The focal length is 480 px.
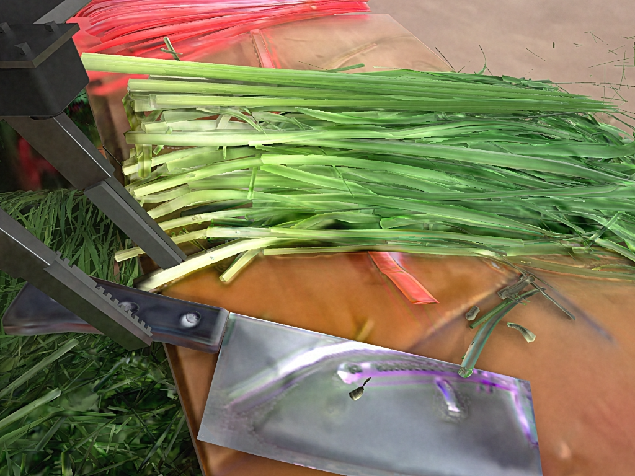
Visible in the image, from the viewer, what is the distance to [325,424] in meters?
0.221

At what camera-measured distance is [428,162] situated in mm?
318

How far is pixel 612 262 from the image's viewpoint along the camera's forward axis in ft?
1.137

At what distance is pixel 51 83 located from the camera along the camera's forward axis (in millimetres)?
139

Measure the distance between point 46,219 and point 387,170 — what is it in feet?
1.443

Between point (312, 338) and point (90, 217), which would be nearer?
point (312, 338)

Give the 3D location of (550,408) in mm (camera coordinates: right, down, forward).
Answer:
(124, 90, 253)

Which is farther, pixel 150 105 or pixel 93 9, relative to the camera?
pixel 93 9

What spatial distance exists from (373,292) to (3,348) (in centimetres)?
40.2

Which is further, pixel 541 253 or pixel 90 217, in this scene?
pixel 90 217

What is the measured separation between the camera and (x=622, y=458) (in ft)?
0.788

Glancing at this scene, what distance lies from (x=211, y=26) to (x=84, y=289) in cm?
38.6

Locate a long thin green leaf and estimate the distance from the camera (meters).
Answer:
(476, 106), 0.339 meters

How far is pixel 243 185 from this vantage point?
28.5cm

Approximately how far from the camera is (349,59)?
1.663ft

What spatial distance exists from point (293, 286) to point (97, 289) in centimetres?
11.8

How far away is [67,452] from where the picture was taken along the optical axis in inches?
14.64

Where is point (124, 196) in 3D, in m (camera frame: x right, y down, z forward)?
(-0.086, -0.019, 0.213)
